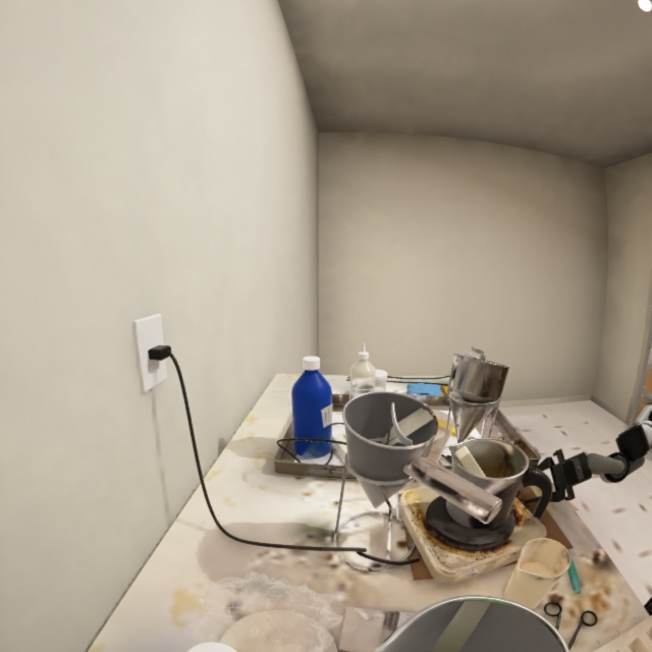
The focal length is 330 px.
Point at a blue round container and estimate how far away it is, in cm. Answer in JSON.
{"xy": [309, 422], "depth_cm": 70.2}
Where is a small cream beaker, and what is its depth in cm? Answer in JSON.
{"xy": [529, 583], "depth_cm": 26.7}
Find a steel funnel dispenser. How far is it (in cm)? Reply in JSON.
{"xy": [362, 456], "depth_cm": 39.2}
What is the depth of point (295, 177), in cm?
175.5
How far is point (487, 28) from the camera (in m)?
1.057
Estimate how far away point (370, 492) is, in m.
0.431
